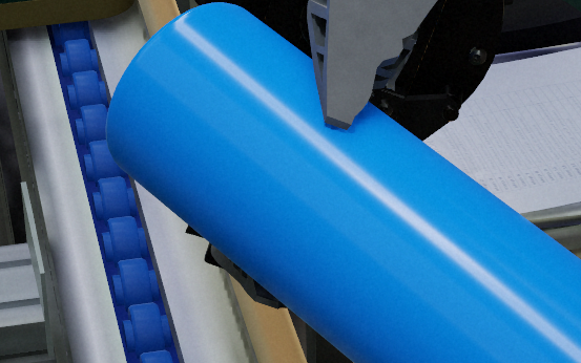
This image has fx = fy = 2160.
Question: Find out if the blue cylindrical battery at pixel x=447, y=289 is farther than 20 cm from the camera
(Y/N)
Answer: Y

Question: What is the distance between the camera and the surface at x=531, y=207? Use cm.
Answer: 106.1 cm

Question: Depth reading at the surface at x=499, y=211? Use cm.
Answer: 38.3 cm

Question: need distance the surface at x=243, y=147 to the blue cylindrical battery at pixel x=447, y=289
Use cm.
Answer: 5.0 cm

